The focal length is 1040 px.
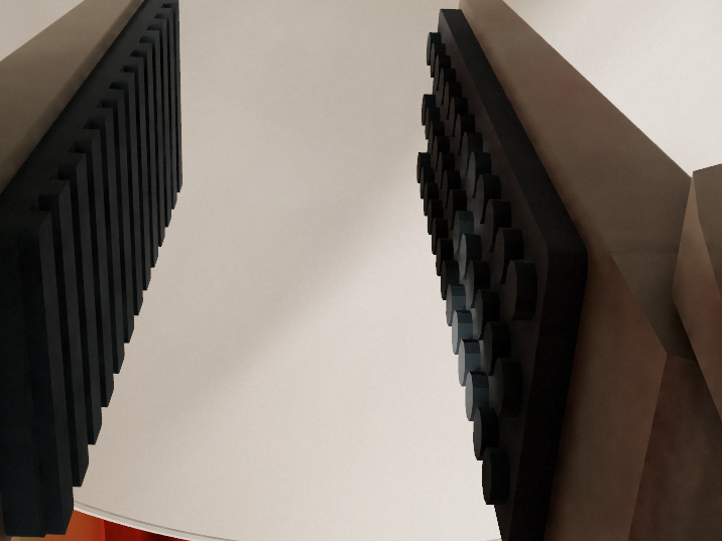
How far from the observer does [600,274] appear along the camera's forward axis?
4.9cm

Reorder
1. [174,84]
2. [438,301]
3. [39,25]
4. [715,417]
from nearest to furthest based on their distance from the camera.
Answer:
[715,417], [174,84], [39,25], [438,301]

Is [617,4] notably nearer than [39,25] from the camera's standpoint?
No

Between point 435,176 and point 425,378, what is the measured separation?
172mm

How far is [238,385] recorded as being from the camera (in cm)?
23.5

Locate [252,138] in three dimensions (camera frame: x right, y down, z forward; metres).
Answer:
(-0.027, -0.033, 0.259)

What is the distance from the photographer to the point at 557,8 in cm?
30.9

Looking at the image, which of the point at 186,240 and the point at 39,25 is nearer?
the point at 39,25

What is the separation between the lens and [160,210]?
90 millimetres

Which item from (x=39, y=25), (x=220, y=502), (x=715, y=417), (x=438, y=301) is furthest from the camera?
(x=438, y=301)

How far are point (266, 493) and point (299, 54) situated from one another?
0.118m

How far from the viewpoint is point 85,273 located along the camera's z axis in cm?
6.1

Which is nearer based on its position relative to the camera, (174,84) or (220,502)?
(174,84)

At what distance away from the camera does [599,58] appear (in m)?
0.303

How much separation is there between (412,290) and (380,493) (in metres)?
0.054

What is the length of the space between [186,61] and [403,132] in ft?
0.231

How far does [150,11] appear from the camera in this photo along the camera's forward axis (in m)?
0.091

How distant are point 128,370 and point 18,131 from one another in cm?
15.5

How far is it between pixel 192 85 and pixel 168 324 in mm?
61

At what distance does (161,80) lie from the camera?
0.292 feet

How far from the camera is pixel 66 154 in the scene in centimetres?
5.9

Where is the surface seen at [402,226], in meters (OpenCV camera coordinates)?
(0.011, -0.012, 0.278)

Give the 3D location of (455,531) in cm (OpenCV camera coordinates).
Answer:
(2.3, 6.4, 25.5)
